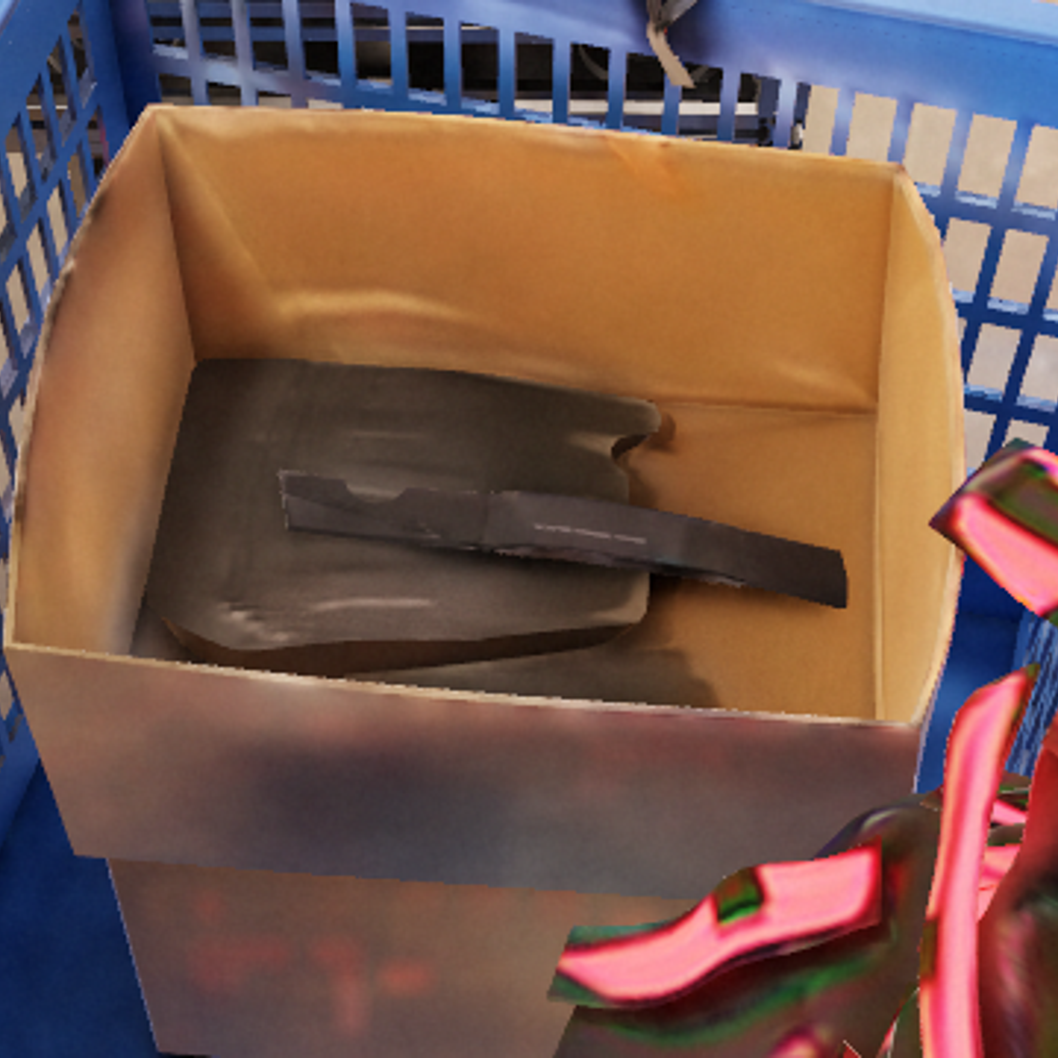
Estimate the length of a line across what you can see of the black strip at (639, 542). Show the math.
True size ≈ 29.7 cm
Edge pixels: (282, 492), (846, 571)
Size in the image = √((846 - 282)² + (571 - 492)²) = 570 px
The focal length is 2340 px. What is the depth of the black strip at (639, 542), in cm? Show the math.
Distance = focal length · true size / size in the image = 2340 · 29.7 / 570 = 121.9 cm
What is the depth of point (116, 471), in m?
1.185
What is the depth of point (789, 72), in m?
1.189
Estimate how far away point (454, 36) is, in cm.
124.0
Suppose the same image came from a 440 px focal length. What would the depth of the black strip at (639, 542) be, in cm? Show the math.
Distance = focal length · true size / size in the image = 440 · 29.7 / 570 = 22.9 cm
